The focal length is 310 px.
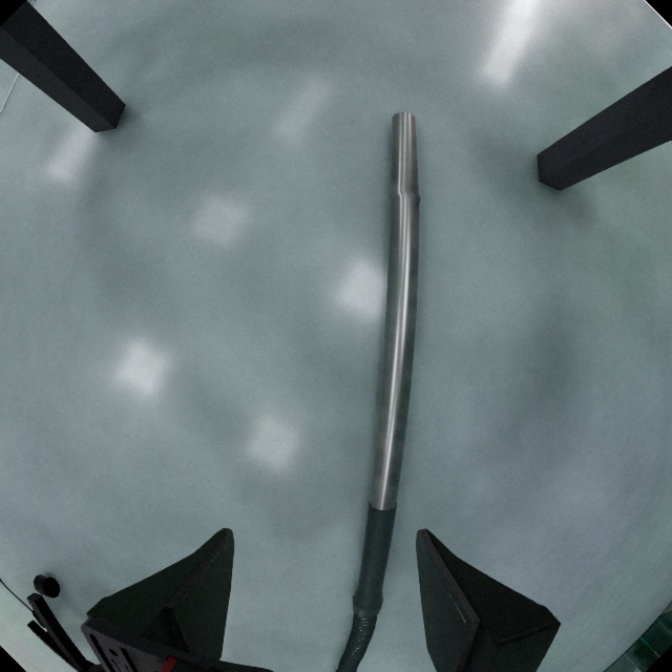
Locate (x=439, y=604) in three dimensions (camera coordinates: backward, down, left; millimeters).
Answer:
(-84, 102, -39)

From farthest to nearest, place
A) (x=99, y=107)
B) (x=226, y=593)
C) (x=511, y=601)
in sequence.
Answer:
(x=99, y=107) → (x=226, y=593) → (x=511, y=601)

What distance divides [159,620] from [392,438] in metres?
0.27

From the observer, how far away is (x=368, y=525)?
0.32 m

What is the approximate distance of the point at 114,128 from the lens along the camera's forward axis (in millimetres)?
288

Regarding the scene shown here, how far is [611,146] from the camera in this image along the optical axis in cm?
19.2

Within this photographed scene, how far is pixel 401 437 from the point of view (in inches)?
12.06

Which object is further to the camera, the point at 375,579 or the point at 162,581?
the point at 375,579

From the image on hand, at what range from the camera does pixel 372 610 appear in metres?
0.31

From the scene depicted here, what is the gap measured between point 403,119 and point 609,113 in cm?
23.3

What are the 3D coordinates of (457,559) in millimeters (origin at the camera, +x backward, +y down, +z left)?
(-95, 87, -47)

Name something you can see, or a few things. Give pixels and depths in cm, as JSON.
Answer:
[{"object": "dark vacuum hose", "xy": [368, 588], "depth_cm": 31.6}, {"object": "silver vacuum wand", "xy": [401, 385], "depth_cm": 30.0}]

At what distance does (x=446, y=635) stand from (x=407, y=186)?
338 millimetres

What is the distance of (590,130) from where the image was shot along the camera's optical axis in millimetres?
210

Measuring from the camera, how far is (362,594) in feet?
1.05

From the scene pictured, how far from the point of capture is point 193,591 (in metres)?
0.08

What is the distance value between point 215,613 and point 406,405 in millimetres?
254

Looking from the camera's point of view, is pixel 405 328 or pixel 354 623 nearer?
pixel 405 328
